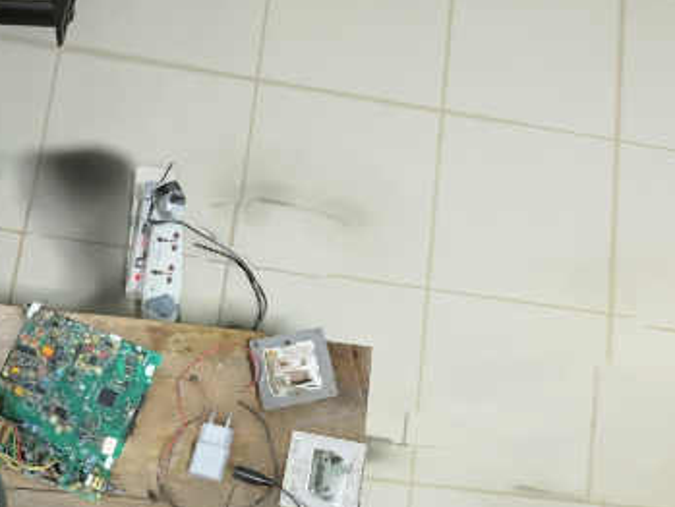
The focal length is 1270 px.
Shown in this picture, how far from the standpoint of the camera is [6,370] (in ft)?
4.851

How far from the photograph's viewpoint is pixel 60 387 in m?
1.481

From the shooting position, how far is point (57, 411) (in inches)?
57.88

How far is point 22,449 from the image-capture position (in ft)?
4.747

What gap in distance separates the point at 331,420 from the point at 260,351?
0.119 meters

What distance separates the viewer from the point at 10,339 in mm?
1494

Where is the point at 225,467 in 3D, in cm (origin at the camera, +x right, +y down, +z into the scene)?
(-12.8, 24.6, 148.2)

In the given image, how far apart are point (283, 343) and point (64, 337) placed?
24.7 centimetres

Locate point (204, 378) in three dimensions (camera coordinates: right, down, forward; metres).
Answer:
(-0.155, 0.146, 1.510)

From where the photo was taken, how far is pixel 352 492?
148.5 centimetres

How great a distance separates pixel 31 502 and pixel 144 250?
2.063 feet

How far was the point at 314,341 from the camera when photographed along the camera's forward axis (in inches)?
59.75

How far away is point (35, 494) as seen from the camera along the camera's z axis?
1.446m
